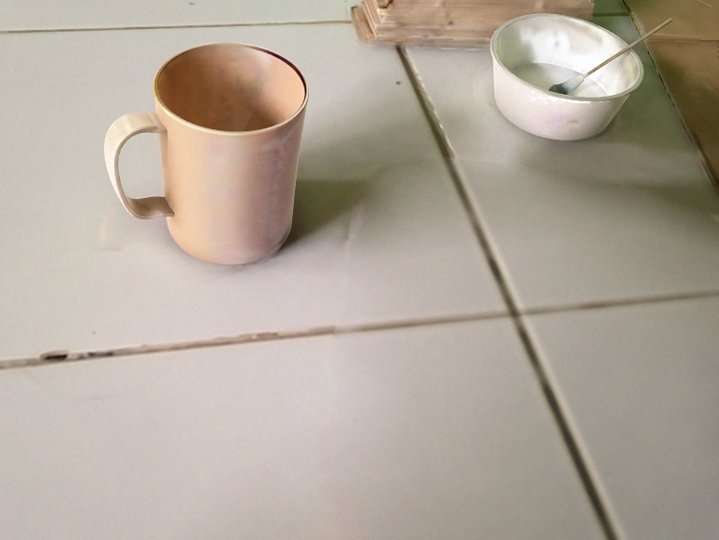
Query: What depth does the camera see pixel column 274, row 232 at (cm)? Leave out the unit.
Result: 56.0
Query: What depth does the camera see the peach mug @ column 230, row 141 at (cm)? Leave out the unit.
Result: 49.3
Query: What depth does the camera see the glue swab @ column 559, row 87 at (cm)? Leave out the unit.
Result: 70.1
Query: What depth does the camera see pixel column 707, row 150 at (cm)? Leave out the unit.
Result: 69.4
Query: What depth does the camera see pixel column 183, row 52 at (cm)? Leave out the unit.
Result: 53.3
